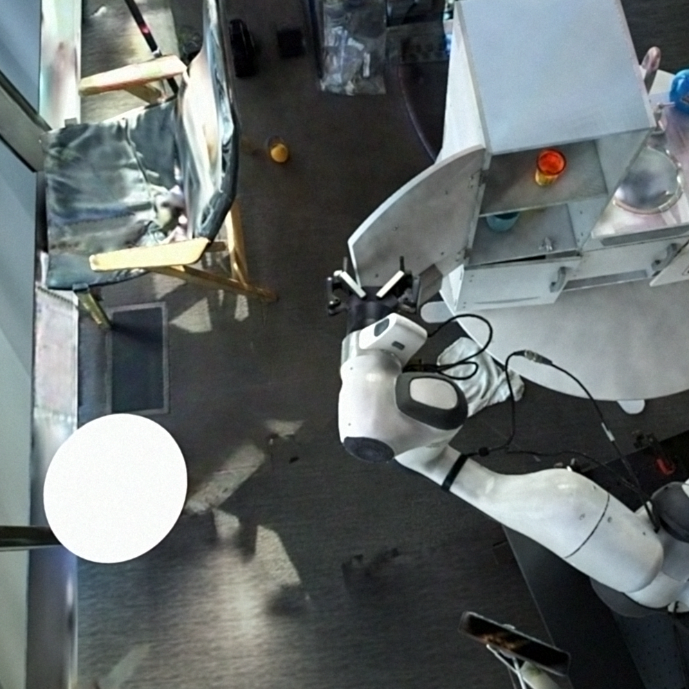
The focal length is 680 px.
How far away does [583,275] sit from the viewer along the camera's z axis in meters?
1.60

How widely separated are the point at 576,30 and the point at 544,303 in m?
0.79

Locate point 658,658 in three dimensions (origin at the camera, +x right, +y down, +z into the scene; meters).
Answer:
(0.697, 0.698, 1.493)

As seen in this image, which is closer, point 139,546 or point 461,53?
point 461,53

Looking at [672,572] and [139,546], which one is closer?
[672,572]

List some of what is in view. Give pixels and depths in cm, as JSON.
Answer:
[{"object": "lounge chair", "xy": [139, 194], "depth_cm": 236.5}]

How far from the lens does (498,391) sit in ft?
8.09

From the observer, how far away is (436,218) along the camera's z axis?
44.16 inches

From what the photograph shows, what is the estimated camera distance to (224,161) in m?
1.83

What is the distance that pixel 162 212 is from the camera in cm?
234.8

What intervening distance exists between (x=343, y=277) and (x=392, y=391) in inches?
9.07

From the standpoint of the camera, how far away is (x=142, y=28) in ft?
8.23

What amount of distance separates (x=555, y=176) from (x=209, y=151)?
124.3 centimetres

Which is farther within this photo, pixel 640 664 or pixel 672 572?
pixel 640 664

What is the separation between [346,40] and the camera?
275.4 centimetres

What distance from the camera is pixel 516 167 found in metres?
1.24

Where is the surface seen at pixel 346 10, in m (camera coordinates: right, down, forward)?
(0.010, -1.314, 2.664)

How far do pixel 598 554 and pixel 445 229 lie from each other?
1.946ft
